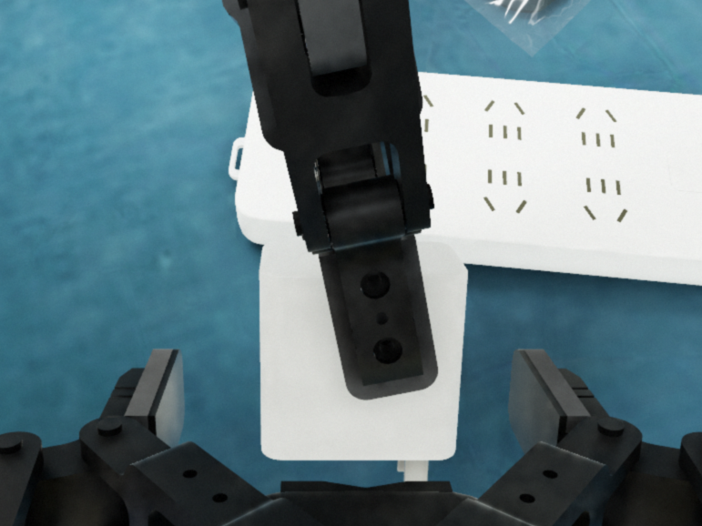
<question>In this picture, how far from the camera is point <287, 490> in cm? Format: JSON</question>
<answer>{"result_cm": 14}</answer>
<question>How far is it from point <211, 397> over to point <16, 256> in cm? Format: JSON</question>
<answer>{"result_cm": 12}</answer>
<question>Which is more close to camera, point <643, 70> or point <464, 121>? Format: JSON</question>
<answer>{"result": "point <464, 121>"}</answer>
<question>I want to know how far point <473, 427> is from point <172, 338>. Answer in cm. Format: JSON</question>
<answer>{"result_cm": 13}</answer>
<question>Tell me the distance between point <643, 70> and point <287, 490>. Answer in cm. Format: JSON</question>
<answer>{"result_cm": 36}</answer>
<question>What's the distance from my viewpoint to point <16, 256> in cm? Format: JSON</question>
<answer>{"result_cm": 35}</answer>
